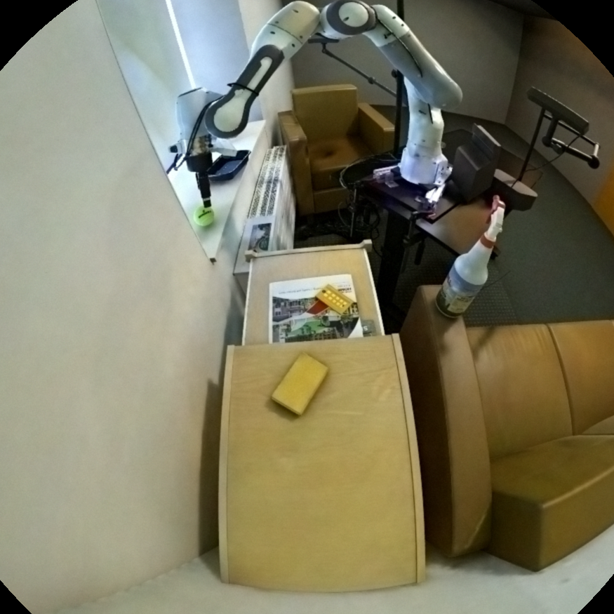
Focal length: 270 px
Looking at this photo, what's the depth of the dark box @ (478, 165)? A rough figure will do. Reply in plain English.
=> The camera is 71 centimetres from the dark box @ (478, 165).
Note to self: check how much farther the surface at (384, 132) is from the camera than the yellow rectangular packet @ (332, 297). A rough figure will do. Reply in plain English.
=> Roughly 68 centimetres farther from the camera.
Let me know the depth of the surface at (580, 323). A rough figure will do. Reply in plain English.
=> Somewhere near 82 centimetres.
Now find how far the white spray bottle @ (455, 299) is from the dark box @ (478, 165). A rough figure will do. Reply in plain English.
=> My estimate is 53 centimetres.
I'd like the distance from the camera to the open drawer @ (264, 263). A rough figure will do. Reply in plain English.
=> Roughly 80 centimetres from the viewpoint.
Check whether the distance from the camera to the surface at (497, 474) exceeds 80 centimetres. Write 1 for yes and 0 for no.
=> 0
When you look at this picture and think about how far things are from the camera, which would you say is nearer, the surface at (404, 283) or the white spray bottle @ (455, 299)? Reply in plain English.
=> Closer: the white spray bottle @ (455, 299)
